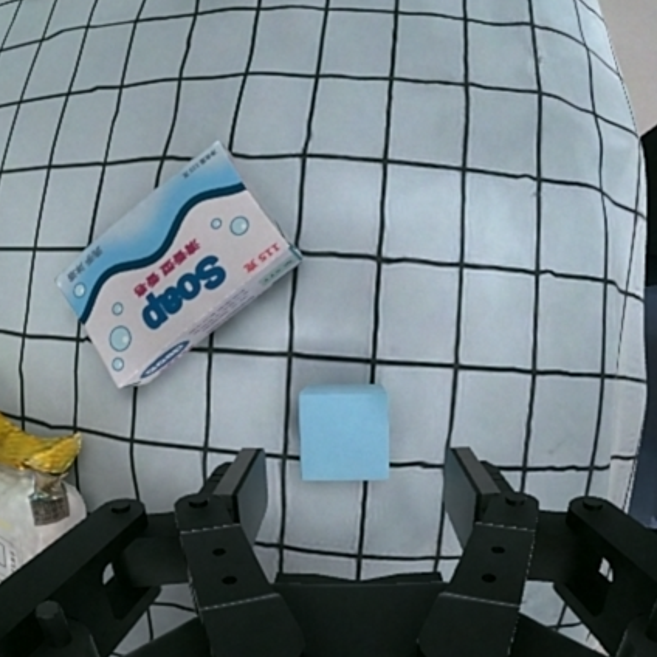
* **the light blue cube seen at (341,416) depth (from camera) (inches):** 7.2
* **the soap box seen at (155,288) z distance from camera (inches):** 7.4
* **the spot at pixel (2,234) depth from viewpoint (inches):** 9.1
* **the spot at pixel (319,151) compared to the spot at pixel (89,601), nearer:** spot at pixel (89,601)
* **camera depth of the spot at pixel (254,206) (inches):** 7.4
* **real distance the soap box seen at (155,288) to the light blue cube seen at (341,416) (inches):** 3.6
